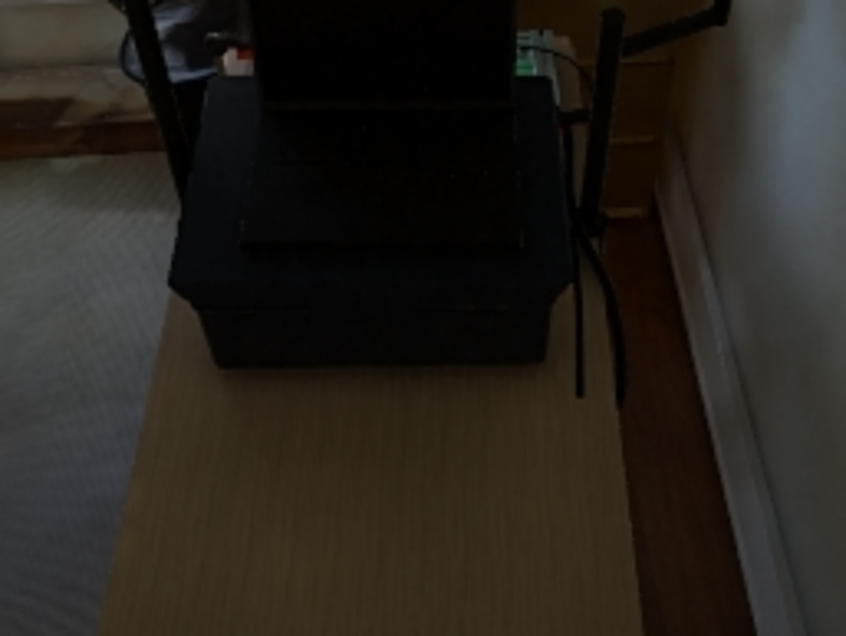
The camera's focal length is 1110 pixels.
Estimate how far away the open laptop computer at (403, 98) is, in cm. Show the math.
Real span ~ 35.1 cm
Endpoints: (257, 98), (516, 98)
Span in pixels = 516 - 257 = 259 px
Depth = focal length * real span / span in pixels = 1110 * 35.1 / 259 = 150.4 cm
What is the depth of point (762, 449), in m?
2.04
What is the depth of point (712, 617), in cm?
202.4
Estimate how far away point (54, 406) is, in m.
2.27
